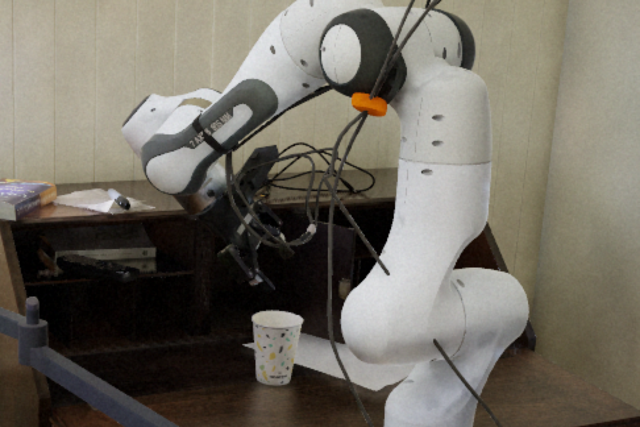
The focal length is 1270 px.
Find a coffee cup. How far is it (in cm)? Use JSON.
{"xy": [283, 344], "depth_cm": 216.4}
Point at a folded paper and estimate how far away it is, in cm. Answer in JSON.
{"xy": [95, 198], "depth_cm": 236.2}
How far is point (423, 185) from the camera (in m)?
1.489
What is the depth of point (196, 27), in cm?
253.7
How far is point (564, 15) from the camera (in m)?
2.920
